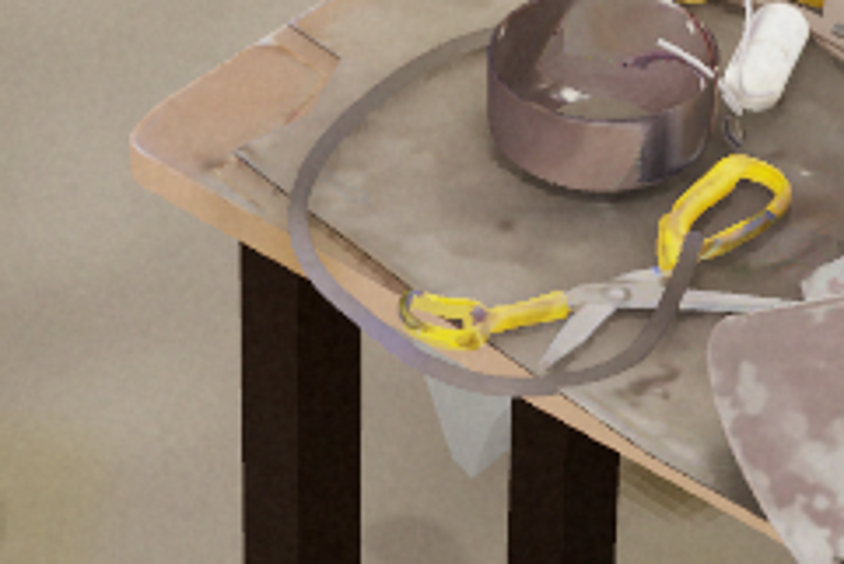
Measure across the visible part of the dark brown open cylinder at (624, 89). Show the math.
Actual span ≈ 10.4 cm
Edge pixels: (487, 89), (717, 89)
Span in pixels = 717 - 487 = 230 px
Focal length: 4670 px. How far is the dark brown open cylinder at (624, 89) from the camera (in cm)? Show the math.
Distance = focal length * actual span / span in pixels = 4670 * 10.4 / 230 = 211.2 cm
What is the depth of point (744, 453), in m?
1.91
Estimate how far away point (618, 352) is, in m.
2.00
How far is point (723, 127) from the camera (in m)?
2.13
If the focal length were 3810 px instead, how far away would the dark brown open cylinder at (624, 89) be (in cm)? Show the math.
Distance = focal length * actual span / span in pixels = 3810 * 10.4 / 230 = 172.3 cm
